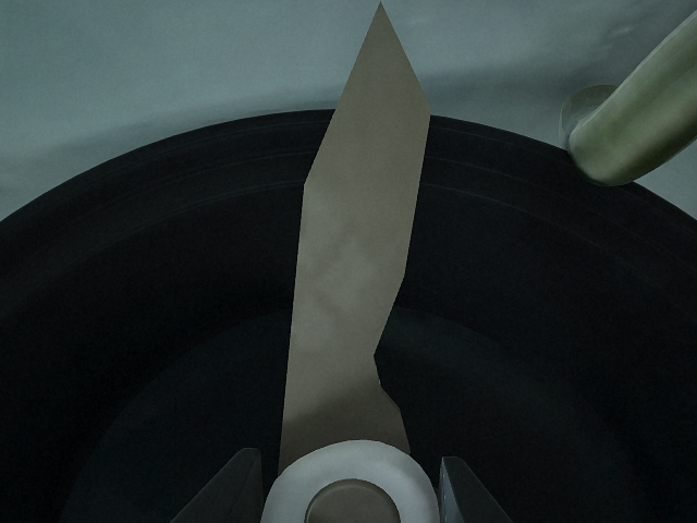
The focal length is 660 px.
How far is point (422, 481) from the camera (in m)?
0.102
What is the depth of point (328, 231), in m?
0.101
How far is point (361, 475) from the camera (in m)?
0.101
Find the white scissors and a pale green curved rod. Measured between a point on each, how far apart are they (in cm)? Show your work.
White scissors: pixel (330, 461), depth ≈ 10.1 cm
Pale green curved rod: pixel (639, 123), depth ≈ 10.8 cm
Gap in the image plane ≈ 7.4 cm
Depth gap = 10.8 - 10.1 = 0.7 cm
Straight-line distance = √(gap in the image plane² + depth gap²) = √(7.4² + 0.7²) = 7.4 cm
